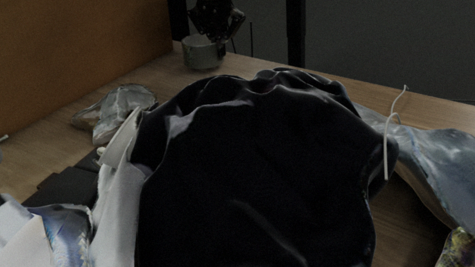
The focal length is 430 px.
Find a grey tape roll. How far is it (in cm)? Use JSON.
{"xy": [192, 52], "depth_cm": 88.5}
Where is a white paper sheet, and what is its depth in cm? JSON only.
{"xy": [35, 251], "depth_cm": 40.9}
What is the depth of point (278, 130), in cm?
45.9
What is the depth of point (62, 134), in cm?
71.5
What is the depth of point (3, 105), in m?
0.70
